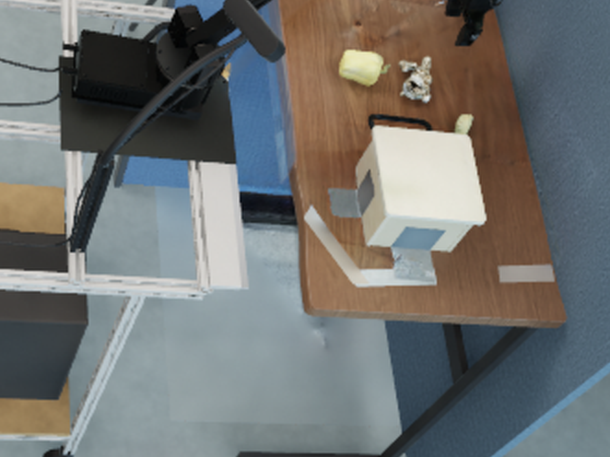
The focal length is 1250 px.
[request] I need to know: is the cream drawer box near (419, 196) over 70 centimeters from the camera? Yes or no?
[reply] Yes
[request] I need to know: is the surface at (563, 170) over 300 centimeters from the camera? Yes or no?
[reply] No
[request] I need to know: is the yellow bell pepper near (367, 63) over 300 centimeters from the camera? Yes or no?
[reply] No
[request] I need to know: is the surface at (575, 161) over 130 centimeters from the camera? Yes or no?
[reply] Yes
